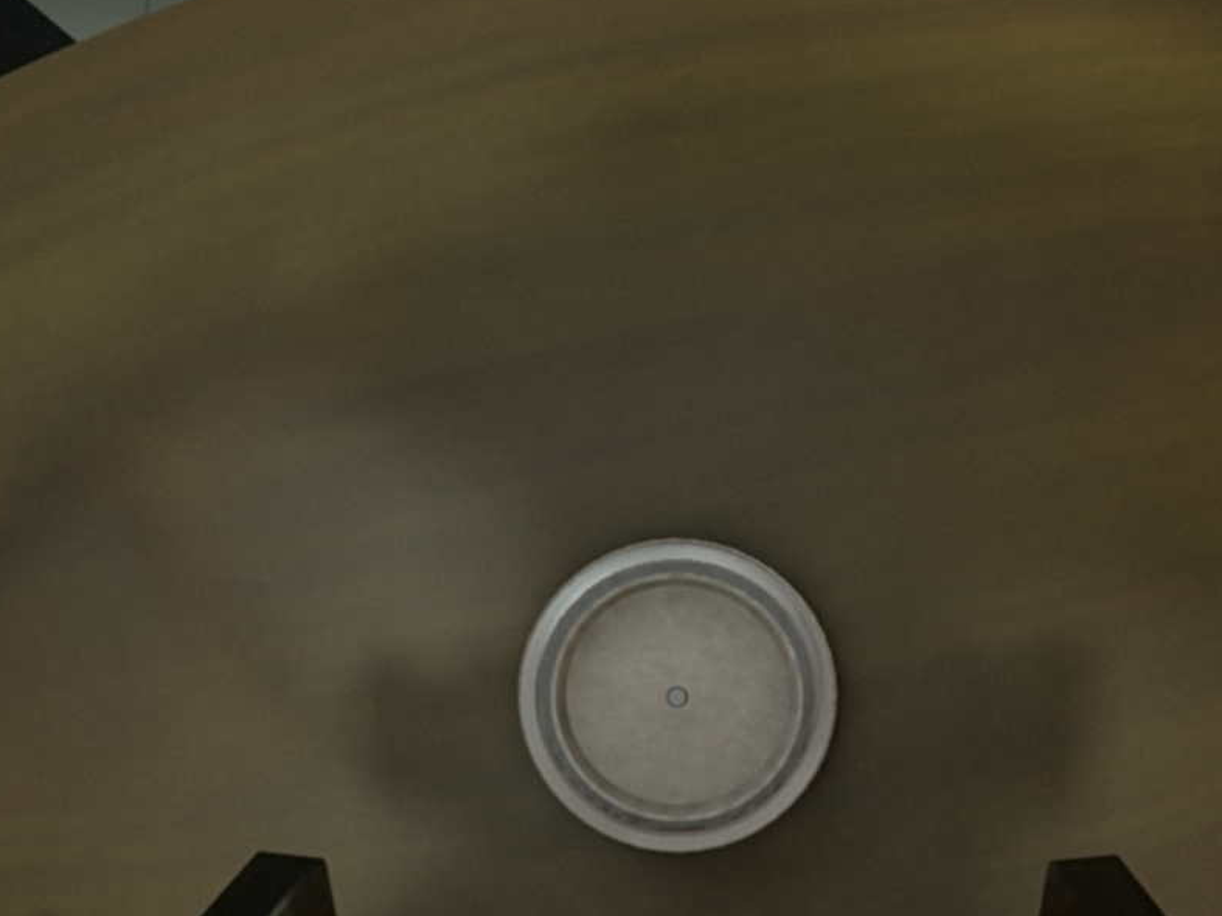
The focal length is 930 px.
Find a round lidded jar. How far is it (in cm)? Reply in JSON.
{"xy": [699, 657], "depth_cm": 17.2}
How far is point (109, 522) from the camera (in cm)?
18.9
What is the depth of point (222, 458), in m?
0.190
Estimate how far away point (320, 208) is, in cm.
19.3
